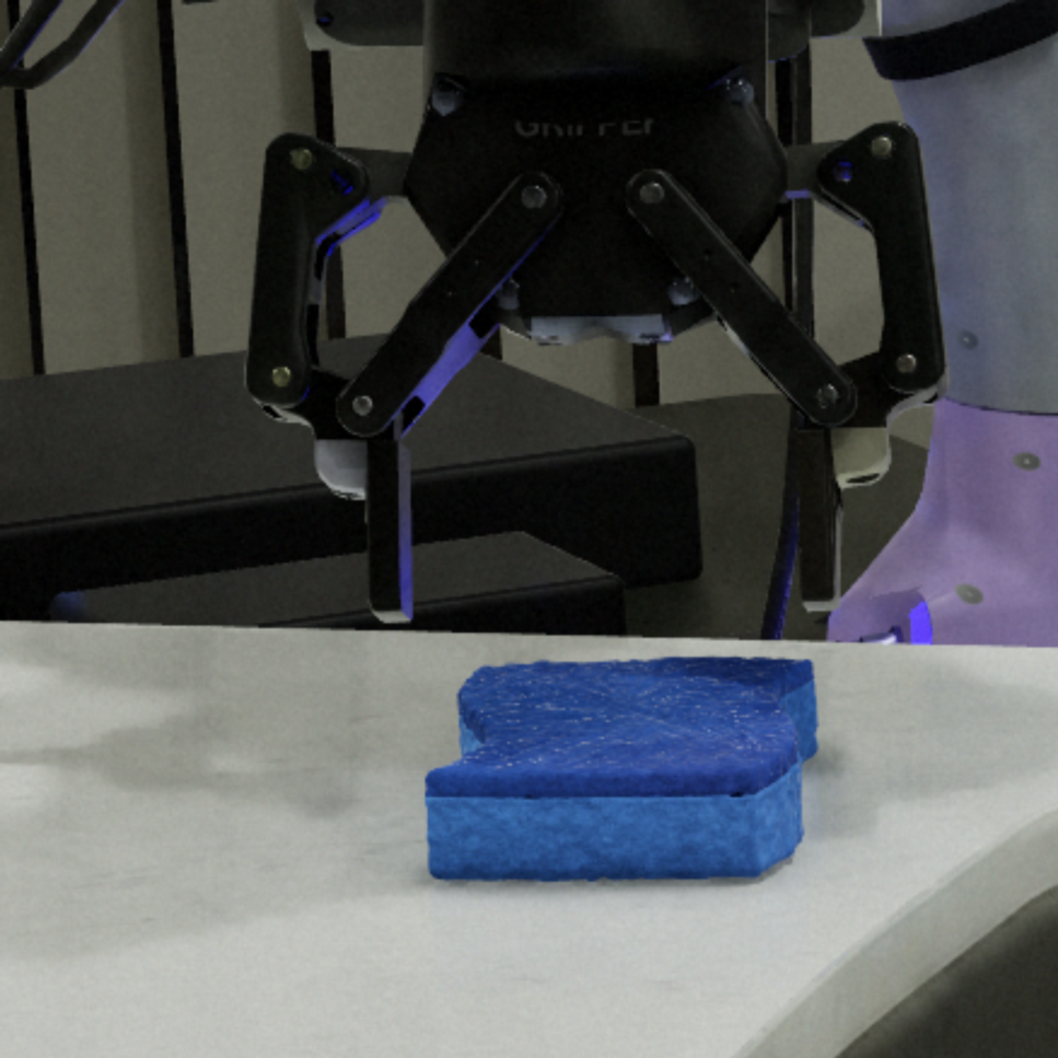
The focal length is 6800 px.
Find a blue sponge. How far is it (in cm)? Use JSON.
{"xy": [619, 742], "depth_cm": 142.8}
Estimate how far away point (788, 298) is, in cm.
338.8
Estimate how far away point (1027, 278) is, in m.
1.89
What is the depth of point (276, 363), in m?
1.45
